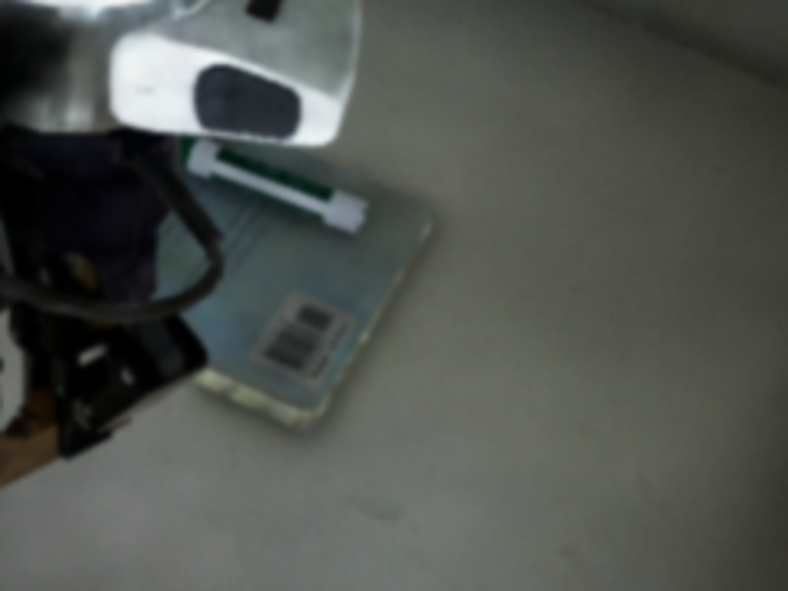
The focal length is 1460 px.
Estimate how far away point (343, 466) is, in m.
0.654
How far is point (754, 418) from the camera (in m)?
0.708
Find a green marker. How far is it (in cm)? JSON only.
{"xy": [301, 198], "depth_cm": 73.9}
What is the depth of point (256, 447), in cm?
65.5
